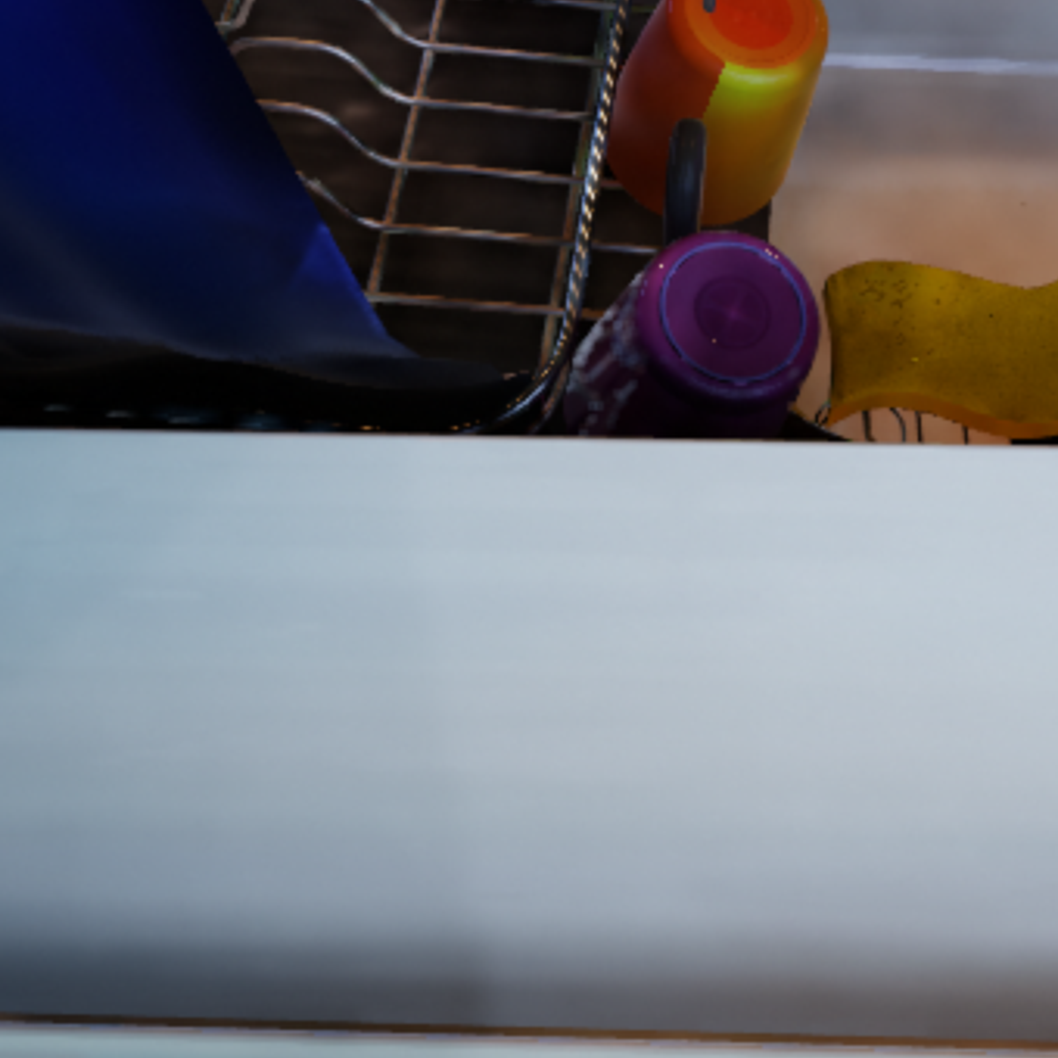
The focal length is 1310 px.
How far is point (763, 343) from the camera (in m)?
0.382
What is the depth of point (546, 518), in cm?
21.7
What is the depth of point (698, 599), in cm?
21.0
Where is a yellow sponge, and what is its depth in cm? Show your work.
Pixel: (1034, 334)
Edges: (952, 419), (962, 274)
Apparent size = sqrt((962 - 952)^2 + (419 - 274)^2) = 145 px
True size ≈ 7.1 cm
Distance = focal length * true size / apparent size = 1310 * 7.1 / 145 = 64.1 cm
